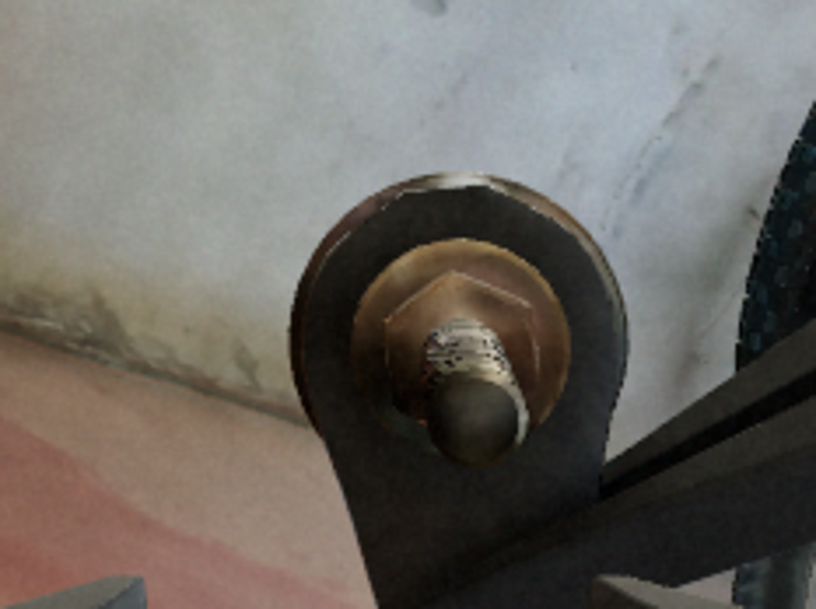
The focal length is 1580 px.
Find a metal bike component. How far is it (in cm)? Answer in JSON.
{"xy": [443, 351], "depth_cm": 16.4}
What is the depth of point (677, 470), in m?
0.184
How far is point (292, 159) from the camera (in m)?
1.013
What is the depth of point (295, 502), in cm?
90.9
